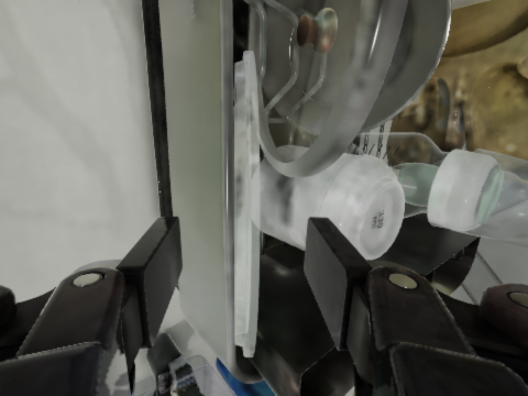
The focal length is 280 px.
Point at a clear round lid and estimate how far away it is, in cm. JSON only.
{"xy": [246, 103], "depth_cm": 9.4}
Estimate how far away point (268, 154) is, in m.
0.186
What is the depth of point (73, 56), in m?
0.192
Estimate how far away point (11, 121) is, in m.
0.180
